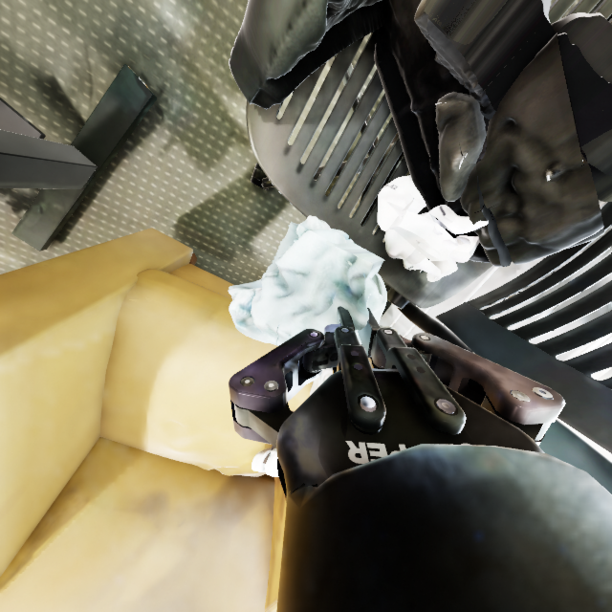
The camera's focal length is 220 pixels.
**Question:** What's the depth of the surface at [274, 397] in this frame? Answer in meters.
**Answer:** 0.081 meters

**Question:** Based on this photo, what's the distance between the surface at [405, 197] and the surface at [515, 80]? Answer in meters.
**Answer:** 0.134 meters

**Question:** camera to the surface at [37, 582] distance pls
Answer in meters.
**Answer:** 0.416 meters

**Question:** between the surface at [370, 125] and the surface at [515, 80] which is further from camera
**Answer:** the surface at [370, 125]

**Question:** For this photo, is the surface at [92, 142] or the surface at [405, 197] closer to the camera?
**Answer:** the surface at [405, 197]

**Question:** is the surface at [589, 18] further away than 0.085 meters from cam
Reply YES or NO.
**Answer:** YES

